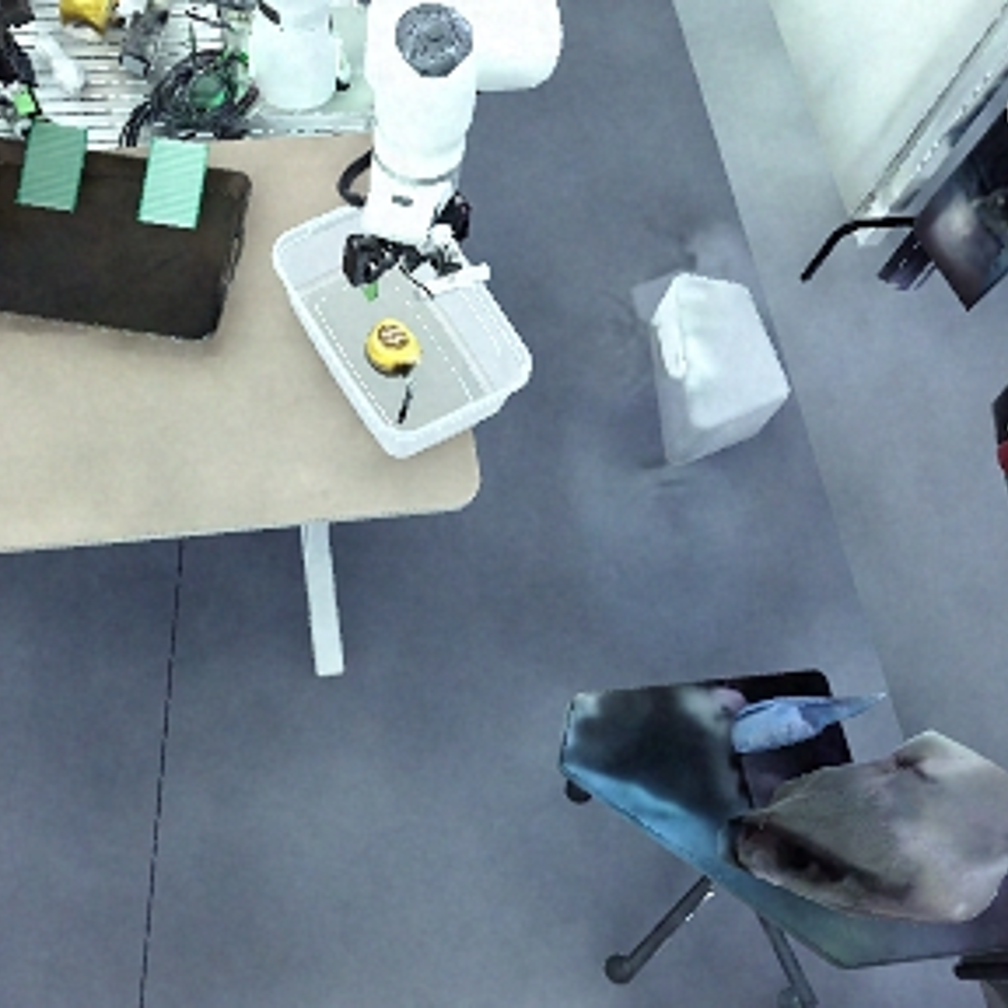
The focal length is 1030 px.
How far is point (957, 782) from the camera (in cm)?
122.3
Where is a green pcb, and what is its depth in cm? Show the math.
Position in the image: (64, 162)
Edge pixels: (45, 205), (60, 126)
Span in pixels = √((60 − 45)² + (205 − 126)²) = 80 px
True span ≈ 11.5 cm
Depth = focal length × true span ÷ span in pixels = 1030 × 11.5 ÷ 80 = 148.1 cm
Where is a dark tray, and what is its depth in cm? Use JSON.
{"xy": [166, 295], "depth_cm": 137.8}
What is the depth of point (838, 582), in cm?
222.6
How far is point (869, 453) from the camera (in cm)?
235.9
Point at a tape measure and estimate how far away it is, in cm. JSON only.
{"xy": [397, 351], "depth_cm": 130.7}
